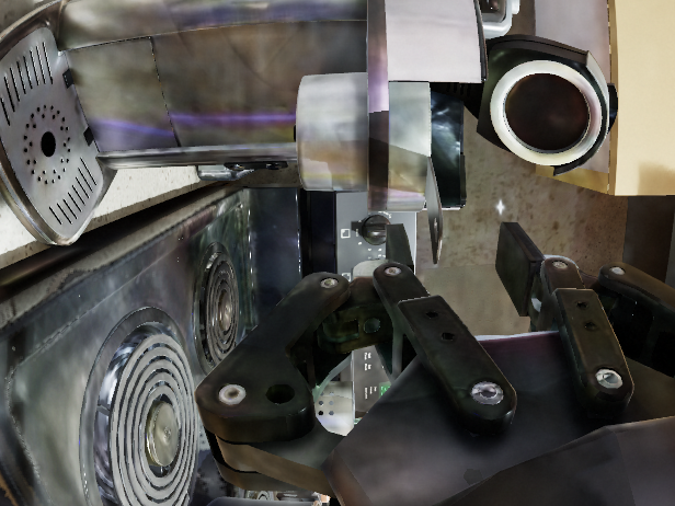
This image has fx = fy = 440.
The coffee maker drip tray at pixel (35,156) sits 9.9 inches from the camera.
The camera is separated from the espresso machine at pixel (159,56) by 10.6 inches.
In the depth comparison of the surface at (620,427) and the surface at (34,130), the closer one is the surface at (620,427).
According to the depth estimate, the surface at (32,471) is 7.4 inches from the camera.
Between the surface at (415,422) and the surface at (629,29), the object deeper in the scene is the surface at (629,29).
